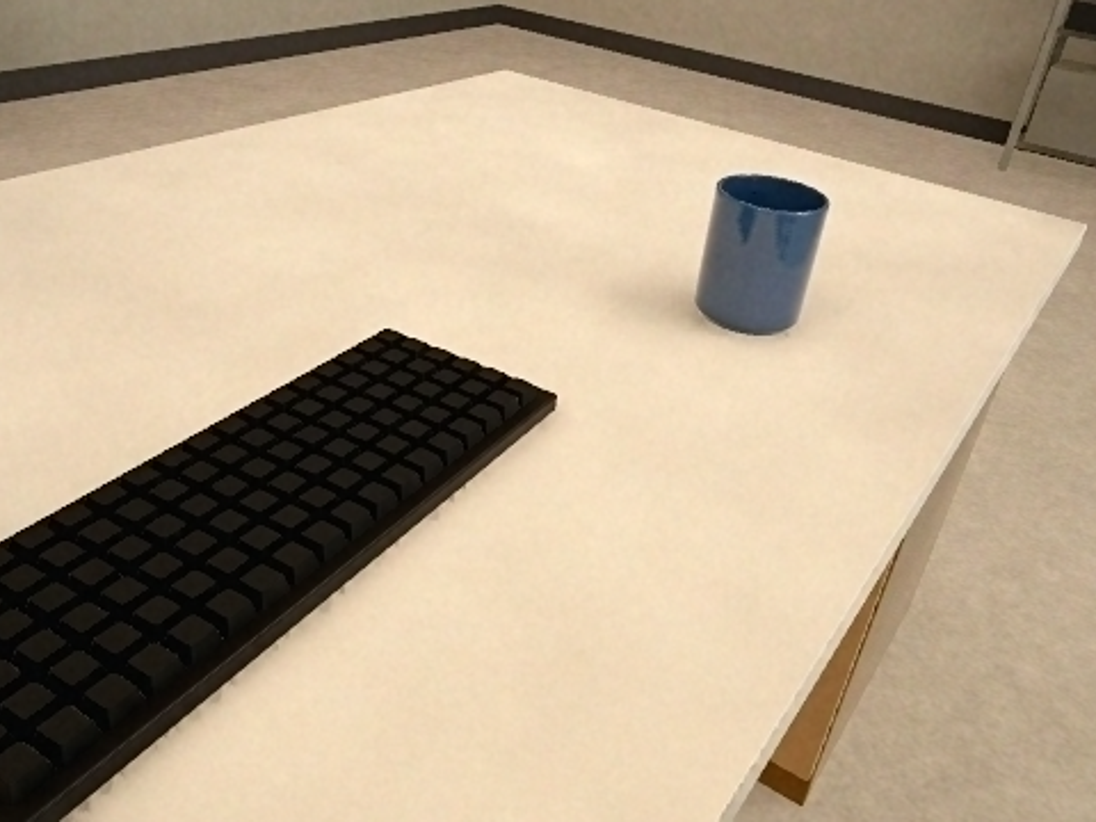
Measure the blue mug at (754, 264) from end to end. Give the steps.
Physical span ≈ 12.2 cm
Endpoints: (738, 332), (777, 176)
Span in the image = √((777 − 738)² + (332 − 176)²) = 161 px
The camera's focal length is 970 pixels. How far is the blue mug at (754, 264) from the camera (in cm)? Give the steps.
Depth = focal length × physical span / span in the image = 970 × 12.2 / 161 = 73.5 cm
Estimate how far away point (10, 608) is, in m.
0.393
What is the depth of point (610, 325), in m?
0.695
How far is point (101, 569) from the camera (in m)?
0.406
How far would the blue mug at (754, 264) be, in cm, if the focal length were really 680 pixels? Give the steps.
Depth = focal length × physical span / span in the image = 680 × 12.2 / 161 = 51.5 cm
